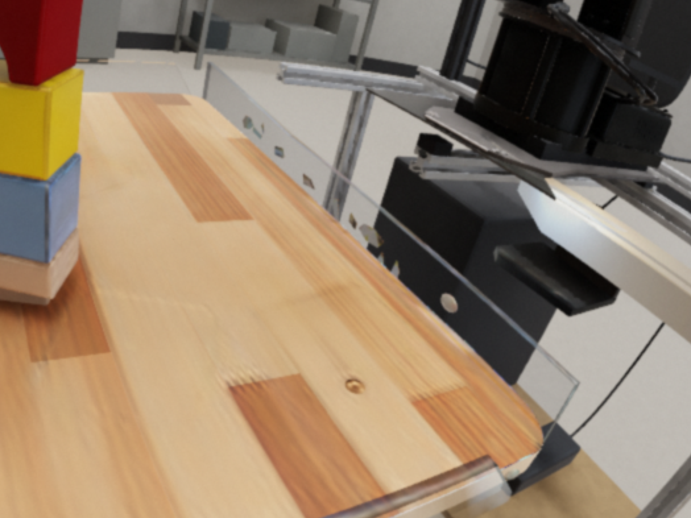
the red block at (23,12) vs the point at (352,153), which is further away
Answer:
point at (352,153)
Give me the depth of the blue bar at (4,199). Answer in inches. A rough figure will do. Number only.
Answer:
6
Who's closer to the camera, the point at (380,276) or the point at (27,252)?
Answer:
point at (27,252)
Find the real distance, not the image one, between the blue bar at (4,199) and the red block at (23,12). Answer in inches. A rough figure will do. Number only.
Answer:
2
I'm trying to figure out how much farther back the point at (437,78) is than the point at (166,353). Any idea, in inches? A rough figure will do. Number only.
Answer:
19
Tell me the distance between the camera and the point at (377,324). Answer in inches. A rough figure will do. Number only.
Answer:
9
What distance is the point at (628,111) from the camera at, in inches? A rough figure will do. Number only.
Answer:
15
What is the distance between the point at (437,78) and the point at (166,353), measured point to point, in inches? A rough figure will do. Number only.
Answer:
23
